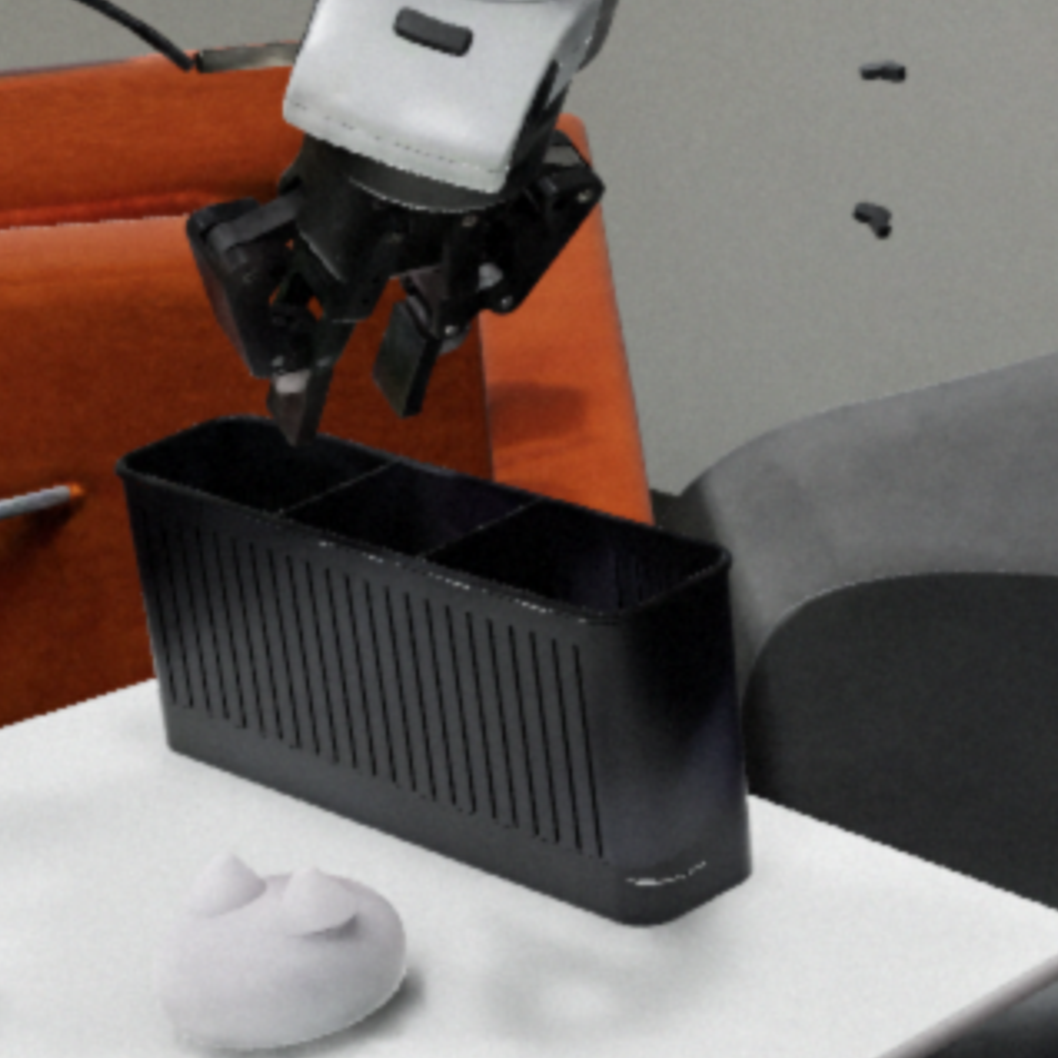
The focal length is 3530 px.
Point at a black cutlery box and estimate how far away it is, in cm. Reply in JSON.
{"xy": [447, 653], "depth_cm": 115.1}
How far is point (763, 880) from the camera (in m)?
1.162
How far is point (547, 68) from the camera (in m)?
0.981
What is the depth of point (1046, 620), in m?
1.943
